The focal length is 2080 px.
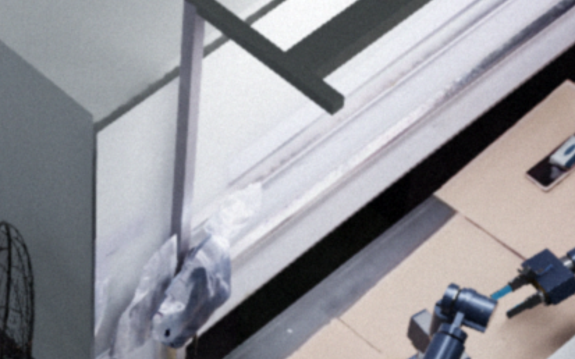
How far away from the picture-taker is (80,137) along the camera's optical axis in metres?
3.849

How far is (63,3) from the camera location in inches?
155.16

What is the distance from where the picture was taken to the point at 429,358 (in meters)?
4.392

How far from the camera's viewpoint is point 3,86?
13.003ft

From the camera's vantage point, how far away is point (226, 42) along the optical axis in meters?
3.985

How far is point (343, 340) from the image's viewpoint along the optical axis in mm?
4846

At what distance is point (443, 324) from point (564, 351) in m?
0.326

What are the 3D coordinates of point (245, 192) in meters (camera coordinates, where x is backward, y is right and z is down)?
(-4.177, -0.084, 0.026)

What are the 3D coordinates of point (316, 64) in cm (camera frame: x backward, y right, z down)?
(-360.0, 5.0, -19.7)

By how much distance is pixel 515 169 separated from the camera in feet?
17.132

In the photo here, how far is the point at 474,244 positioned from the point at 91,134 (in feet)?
4.947

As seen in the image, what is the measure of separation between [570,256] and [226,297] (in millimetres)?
918

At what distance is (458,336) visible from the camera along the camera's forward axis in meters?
4.411

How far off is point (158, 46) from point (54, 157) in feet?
0.986

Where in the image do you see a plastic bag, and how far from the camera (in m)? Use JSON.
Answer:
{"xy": [148, 315], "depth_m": 4.259}

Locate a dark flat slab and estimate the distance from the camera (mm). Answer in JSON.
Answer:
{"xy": [546, 178], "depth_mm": 5197}
